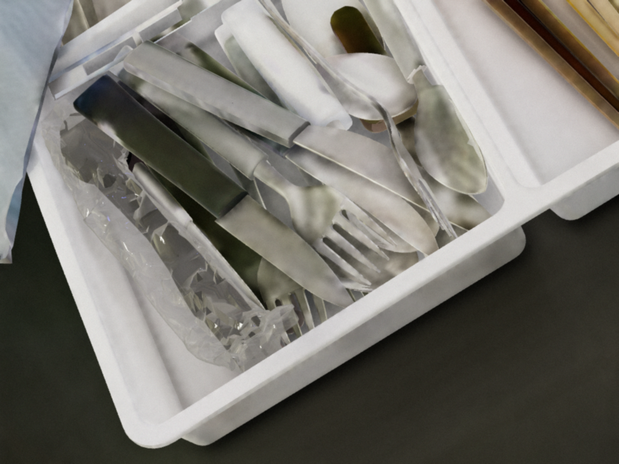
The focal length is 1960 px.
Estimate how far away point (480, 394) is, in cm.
80.5
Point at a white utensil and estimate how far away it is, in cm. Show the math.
Position in the image: (269, 45)
Endpoints: (268, 84), (305, 55)
Apparent size = √((305 − 268)² + (84 − 55)²) = 47 px
Actual size ≈ 2.2 cm
Distance from the camera = focal length × actual size ÷ apparent size = 1960 × 2.2 ÷ 47 = 91.7 cm
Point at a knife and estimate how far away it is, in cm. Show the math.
Position in the image: (124, 112)
Endpoints: (207, 210), (232, 179)
Apparent size = √((232 − 207)² + (210 − 179)²) = 40 px
Actual size ≈ 1.8 cm
Distance from the camera = focal length × actual size ÷ apparent size = 1960 × 1.8 ÷ 40 = 88.2 cm
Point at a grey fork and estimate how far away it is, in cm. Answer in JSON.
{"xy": [326, 202], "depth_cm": 84.4}
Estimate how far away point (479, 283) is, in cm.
82.9
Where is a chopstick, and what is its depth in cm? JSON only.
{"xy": [535, 22], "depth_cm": 86.6}
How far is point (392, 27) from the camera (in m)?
0.873
